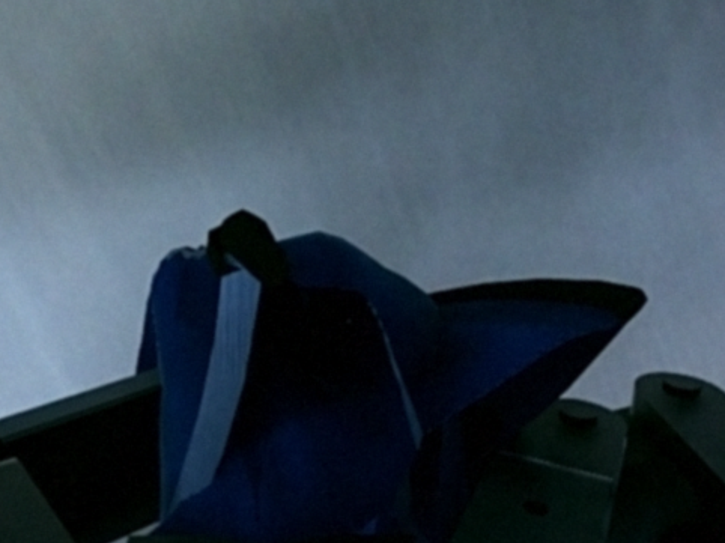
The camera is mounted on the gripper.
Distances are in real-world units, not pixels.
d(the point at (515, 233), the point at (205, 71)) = 9.4 cm
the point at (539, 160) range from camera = 21.9 cm
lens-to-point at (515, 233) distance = 22.4 cm
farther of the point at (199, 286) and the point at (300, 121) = the point at (300, 121)
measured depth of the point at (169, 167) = 20.9 cm
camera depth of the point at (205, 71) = 20.3 cm
